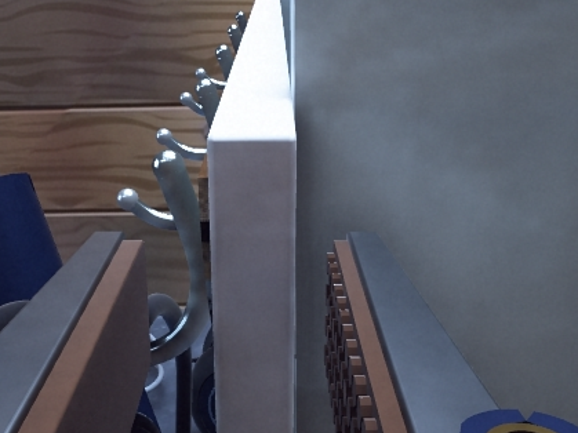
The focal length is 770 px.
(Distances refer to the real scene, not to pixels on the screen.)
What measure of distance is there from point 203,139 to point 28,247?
1.891 feet

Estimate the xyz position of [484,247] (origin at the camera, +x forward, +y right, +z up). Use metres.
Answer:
(0.142, 0.036, -0.006)

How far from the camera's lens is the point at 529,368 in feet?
0.495

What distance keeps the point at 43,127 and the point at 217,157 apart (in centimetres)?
83.5

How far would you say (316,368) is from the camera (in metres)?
0.149

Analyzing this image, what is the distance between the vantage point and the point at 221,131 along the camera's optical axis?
10.5 cm

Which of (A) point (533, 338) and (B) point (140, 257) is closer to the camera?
(B) point (140, 257)

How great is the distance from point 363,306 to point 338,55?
2.18 inches

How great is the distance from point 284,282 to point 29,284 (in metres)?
0.249

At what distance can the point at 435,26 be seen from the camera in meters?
0.128

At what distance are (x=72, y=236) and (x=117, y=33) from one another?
0.252 meters

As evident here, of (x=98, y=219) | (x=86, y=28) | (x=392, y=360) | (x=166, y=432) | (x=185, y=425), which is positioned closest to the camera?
(x=392, y=360)

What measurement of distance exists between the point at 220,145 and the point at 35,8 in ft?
2.669

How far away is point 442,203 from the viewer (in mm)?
138

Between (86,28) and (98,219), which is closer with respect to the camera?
(86,28)

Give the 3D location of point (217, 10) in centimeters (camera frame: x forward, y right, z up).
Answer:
(85.2, -7.9, 22.5)

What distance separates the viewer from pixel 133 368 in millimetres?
100

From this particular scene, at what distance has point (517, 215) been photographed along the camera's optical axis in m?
0.140

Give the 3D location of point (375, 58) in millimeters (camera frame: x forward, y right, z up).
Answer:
(129, 14, 26)

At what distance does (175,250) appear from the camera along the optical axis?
949 mm

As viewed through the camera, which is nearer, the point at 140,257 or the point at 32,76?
the point at 140,257

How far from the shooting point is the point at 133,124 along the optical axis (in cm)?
89.2

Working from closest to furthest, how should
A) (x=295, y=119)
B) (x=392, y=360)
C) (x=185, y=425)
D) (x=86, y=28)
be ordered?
(x=392, y=360) < (x=295, y=119) < (x=185, y=425) < (x=86, y=28)
